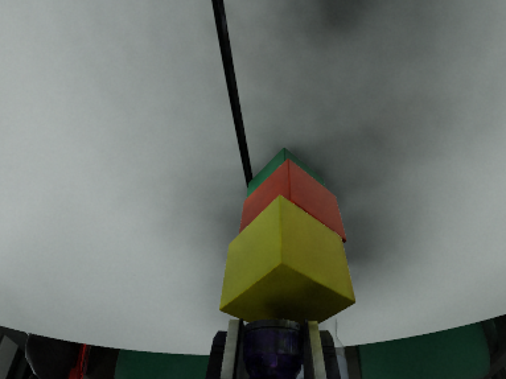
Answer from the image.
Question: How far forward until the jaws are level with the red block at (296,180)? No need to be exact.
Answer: The red block at (296,180): 3 in.

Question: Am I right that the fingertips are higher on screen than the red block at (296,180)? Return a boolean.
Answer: False.

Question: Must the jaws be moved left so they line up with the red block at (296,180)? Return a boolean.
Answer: False

